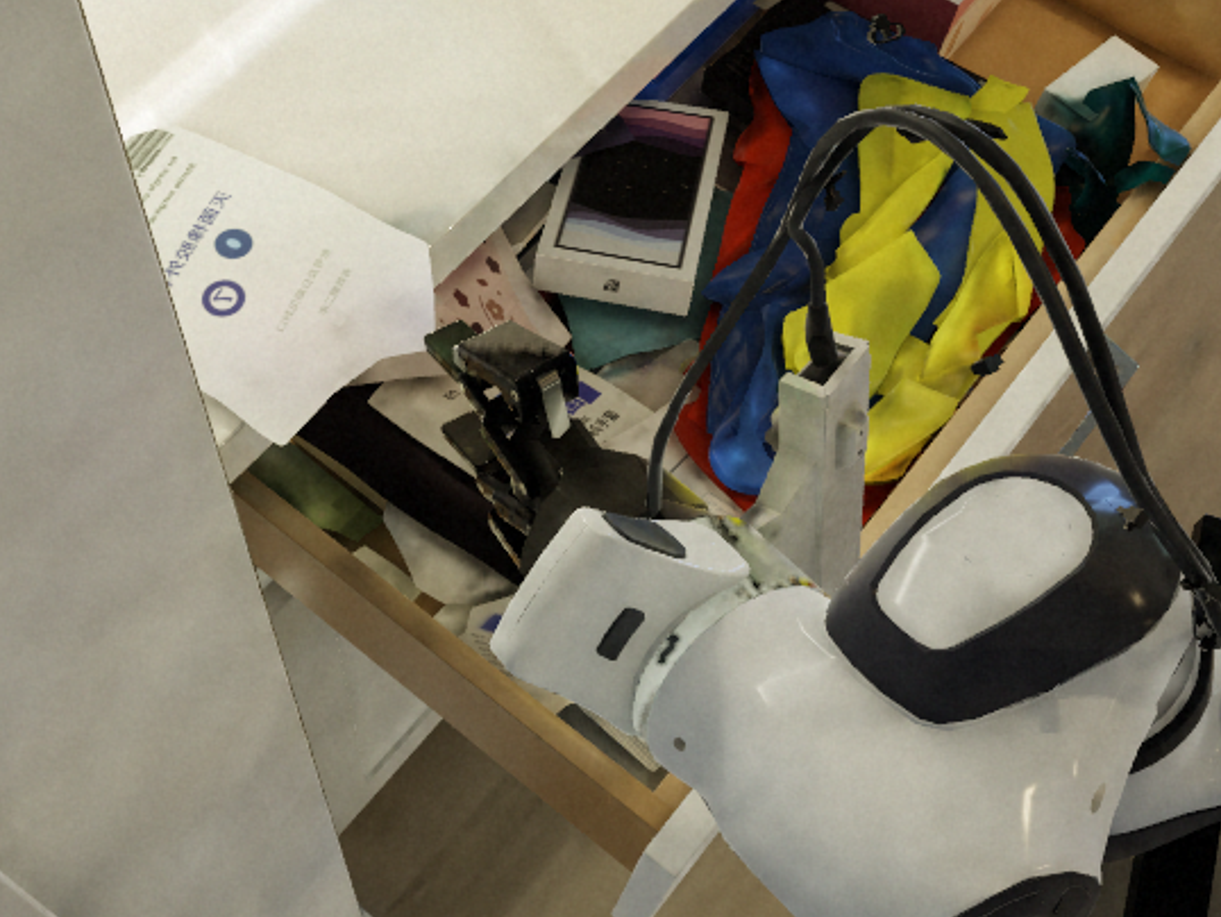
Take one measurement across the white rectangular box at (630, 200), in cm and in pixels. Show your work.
Physical size ≈ 9.7 cm
Endpoints: (558, 185), (707, 216)
Size in the image = √((707 - 558)² + (216 - 185)²) = 152 px
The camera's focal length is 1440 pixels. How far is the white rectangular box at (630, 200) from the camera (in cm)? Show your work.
Depth = focal length × physical size / size in the image = 1440 × 9.7 / 152 = 91.9 cm
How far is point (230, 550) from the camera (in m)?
0.579
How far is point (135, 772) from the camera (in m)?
0.646
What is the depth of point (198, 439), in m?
0.501
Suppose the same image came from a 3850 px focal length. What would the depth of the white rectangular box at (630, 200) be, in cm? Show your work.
Depth = focal length × physical size / size in the image = 3850 × 9.7 / 152 = 245.7 cm
